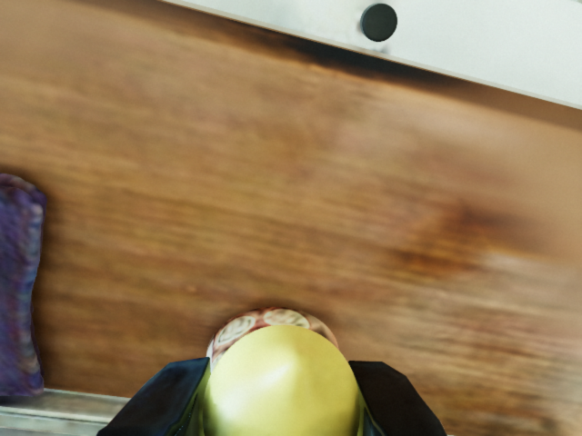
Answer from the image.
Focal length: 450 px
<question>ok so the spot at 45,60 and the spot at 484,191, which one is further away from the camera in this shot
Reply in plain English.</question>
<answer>Looks like the spot at 484,191.</answer>
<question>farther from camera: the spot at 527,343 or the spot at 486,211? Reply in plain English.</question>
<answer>The spot at 527,343, it's more distant.</answer>
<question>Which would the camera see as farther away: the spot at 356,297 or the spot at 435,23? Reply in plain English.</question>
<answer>The farther one is the spot at 356,297.</answer>
